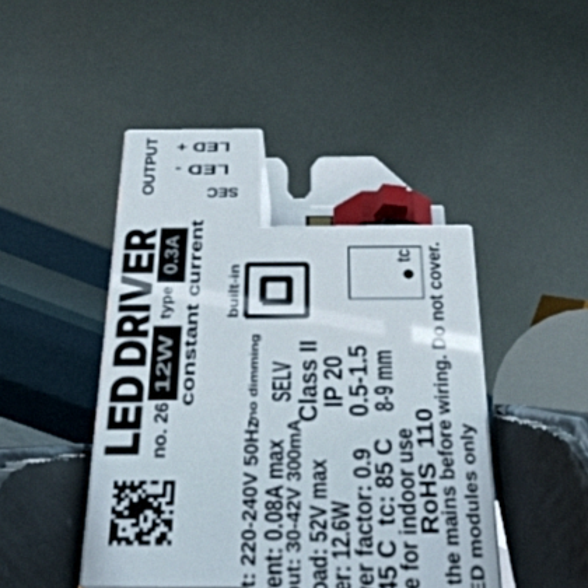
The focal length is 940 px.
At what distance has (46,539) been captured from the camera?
0.273 feet

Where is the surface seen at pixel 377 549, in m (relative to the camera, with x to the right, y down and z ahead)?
(0.008, 0.024, 0.091)

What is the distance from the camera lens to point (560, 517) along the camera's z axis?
0.073 metres

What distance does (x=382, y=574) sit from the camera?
0.090 metres

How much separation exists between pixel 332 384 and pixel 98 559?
0.028 metres

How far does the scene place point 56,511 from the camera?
0.086 metres

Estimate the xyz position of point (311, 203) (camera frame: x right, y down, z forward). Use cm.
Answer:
(0.3, -1.3, 13.2)

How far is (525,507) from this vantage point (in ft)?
0.277

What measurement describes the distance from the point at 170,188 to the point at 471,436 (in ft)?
0.140

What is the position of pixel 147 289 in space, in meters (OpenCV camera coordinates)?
(-0.016, -0.001, 0.102)

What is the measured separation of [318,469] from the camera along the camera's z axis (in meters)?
0.094

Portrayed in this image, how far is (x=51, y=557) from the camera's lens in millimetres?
85

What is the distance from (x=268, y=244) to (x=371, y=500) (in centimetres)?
2.9

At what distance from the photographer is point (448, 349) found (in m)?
0.098

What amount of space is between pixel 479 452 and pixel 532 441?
13mm

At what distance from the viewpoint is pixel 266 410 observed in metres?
0.096
